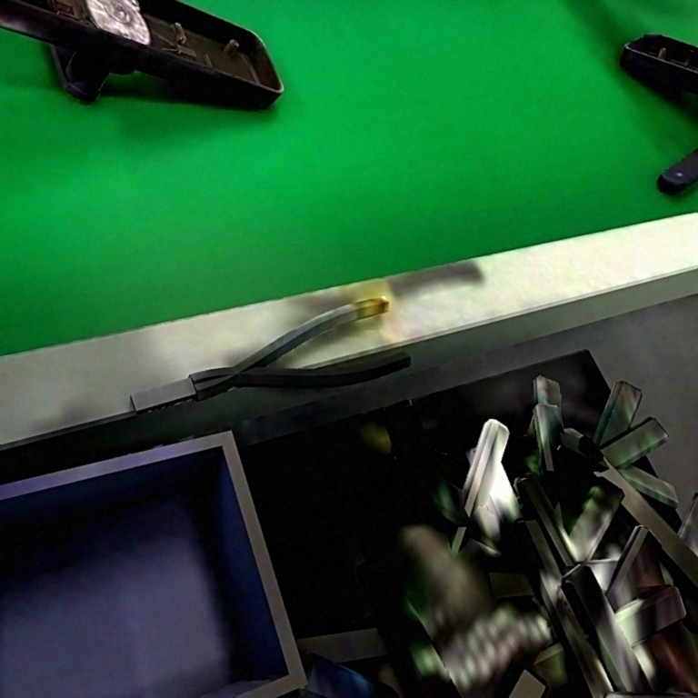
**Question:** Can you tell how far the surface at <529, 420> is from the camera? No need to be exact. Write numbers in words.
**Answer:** Forty-seven centimetres.

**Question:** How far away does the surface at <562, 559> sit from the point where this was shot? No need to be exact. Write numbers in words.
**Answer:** Thirty-seven centimetres.

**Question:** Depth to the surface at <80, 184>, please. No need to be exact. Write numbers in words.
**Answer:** Forty-four centimetres.

